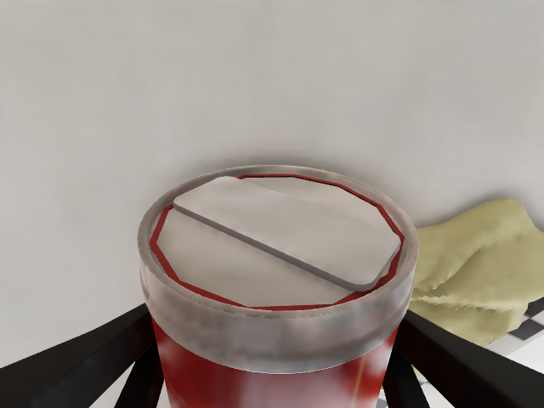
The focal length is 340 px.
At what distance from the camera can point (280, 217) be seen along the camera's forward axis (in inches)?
3.21

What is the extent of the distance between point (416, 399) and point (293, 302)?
55 mm

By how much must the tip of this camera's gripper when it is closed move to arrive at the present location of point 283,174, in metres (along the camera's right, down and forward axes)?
(0.003, -0.044, -0.002)

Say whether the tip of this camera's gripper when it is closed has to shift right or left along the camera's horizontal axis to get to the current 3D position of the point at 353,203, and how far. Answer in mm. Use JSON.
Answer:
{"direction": "right", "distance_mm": 22}

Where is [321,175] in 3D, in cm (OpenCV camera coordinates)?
(1.6, -0.9, 10.6)

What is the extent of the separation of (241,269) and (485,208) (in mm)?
98

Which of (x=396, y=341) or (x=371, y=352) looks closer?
(x=371, y=352)

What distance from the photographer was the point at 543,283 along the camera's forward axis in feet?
0.41

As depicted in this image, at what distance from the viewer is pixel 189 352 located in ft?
0.21

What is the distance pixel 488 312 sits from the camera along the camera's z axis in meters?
0.14

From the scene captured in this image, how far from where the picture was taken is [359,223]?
0.261 ft

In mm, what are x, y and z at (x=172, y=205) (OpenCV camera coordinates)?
(-26, 0, 89)

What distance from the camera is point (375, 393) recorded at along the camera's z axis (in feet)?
0.26

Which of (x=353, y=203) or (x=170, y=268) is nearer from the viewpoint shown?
(x=170, y=268)

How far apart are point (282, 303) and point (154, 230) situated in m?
0.04

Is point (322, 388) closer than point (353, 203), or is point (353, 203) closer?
point (322, 388)

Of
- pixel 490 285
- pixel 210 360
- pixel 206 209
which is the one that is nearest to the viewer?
pixel 210 360

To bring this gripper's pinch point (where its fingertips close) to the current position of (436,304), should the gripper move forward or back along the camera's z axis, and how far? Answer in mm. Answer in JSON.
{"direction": "forward", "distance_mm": 29}

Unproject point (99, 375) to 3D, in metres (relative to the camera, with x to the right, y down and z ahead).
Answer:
(-0.033, 0.033, 0.065)

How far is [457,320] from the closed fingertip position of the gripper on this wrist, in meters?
0.08

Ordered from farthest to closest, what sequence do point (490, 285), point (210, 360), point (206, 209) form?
1. point (490, 285)
2. point (206, 209)
3. point (210, 360)

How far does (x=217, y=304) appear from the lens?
0.183 feet

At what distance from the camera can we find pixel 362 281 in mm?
62

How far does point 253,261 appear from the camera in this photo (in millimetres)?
70

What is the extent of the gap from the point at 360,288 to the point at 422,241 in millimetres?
76
